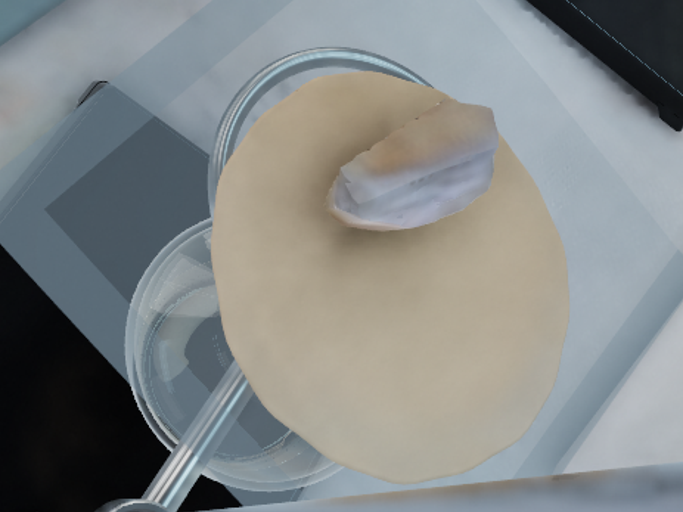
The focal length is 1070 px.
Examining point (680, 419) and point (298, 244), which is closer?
point (298, 244)

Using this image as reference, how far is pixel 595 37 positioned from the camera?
43.5cm

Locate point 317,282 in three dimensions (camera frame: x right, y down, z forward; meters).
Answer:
(-0.005, 0.005, 0.207)

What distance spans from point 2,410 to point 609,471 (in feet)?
0.852

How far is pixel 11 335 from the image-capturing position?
1.002 ft

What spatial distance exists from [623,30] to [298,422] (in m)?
0.297

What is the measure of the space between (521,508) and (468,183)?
0.134m

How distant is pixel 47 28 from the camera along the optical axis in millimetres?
351

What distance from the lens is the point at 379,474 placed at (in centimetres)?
20.4

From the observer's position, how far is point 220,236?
19.9 cm

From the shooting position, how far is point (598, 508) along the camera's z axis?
6.3 cm

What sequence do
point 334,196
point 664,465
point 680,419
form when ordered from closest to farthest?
1. point 664,465
2. point 334,196
3. point 680,419

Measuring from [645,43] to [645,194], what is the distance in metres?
0.063

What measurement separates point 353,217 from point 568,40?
27.8 cm

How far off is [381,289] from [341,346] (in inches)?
0.60

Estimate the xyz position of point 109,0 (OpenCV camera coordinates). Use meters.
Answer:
(-0.079, -0.087, 0.363)

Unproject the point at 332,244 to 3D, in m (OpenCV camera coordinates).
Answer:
(-0.002, -0.002, 0.210)

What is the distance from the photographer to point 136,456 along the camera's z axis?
1.016 ft

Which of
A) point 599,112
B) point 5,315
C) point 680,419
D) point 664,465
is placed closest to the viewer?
point 664,465

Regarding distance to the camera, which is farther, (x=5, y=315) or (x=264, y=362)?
(x=5, y=315)

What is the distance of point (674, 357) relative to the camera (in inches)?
14.93

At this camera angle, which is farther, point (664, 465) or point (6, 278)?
point (6, 278)

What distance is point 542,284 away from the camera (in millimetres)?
233
